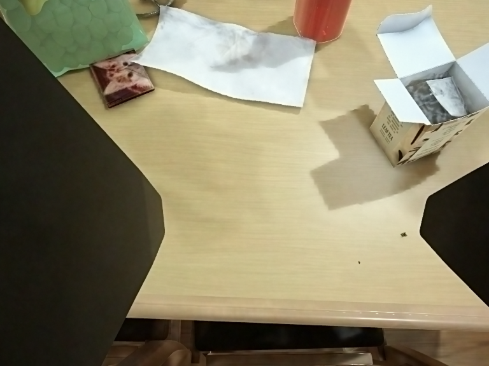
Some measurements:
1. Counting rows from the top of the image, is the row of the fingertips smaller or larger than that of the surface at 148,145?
larger
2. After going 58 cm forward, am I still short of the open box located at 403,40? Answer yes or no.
no
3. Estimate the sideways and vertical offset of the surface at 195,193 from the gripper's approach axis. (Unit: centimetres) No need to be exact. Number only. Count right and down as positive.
(-8, 15)
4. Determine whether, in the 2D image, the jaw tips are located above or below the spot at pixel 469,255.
above
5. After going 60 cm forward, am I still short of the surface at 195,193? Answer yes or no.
no
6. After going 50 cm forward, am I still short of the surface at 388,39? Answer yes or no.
no
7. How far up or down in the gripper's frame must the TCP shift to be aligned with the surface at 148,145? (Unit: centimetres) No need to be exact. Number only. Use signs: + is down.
10
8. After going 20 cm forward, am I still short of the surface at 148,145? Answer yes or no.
yes
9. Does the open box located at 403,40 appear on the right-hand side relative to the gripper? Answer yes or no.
yes
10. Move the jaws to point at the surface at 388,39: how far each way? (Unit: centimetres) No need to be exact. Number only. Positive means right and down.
(16, -4)
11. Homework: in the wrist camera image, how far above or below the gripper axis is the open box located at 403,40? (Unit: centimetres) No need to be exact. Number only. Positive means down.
-4
